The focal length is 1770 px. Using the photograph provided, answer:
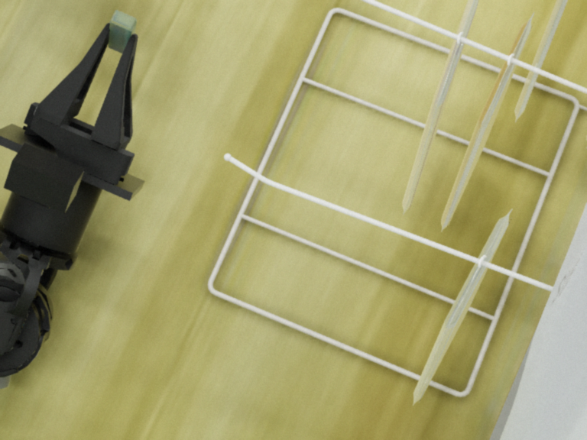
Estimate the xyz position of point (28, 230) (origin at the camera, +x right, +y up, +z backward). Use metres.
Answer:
(-0.179, -0.007, -1.195)

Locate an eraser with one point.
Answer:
[118, 21]

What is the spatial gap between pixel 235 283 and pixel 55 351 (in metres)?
0.144

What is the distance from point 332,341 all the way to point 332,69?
0.221 metres

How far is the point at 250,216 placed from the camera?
4.416 feet

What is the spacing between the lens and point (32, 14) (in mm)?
1392

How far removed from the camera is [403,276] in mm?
1335

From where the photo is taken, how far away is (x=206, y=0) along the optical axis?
140.0 centimetres

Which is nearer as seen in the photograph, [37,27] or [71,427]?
[71,427]

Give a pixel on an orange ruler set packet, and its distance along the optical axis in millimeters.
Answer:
(466,172), 1172 millimeters

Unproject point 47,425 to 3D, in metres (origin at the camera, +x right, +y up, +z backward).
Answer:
(-0.180, -0.151, -1.293)

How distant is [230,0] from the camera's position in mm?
1401

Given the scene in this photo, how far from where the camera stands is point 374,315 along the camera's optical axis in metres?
1.325

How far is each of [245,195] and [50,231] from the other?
0.204 m

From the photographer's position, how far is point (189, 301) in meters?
1.324

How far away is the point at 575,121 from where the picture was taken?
4.518ft

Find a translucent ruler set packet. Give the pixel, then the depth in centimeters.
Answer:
(537, 60), 121.8 centimeters

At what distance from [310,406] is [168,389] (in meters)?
0.106
